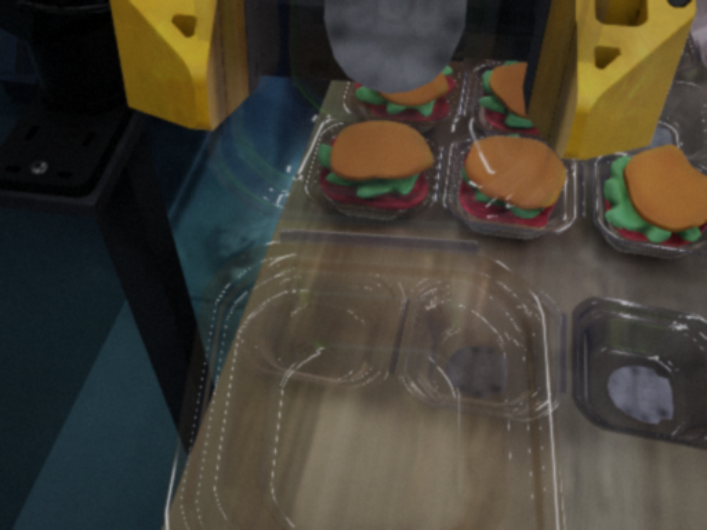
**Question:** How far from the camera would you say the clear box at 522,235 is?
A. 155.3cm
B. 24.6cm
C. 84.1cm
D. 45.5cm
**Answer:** D

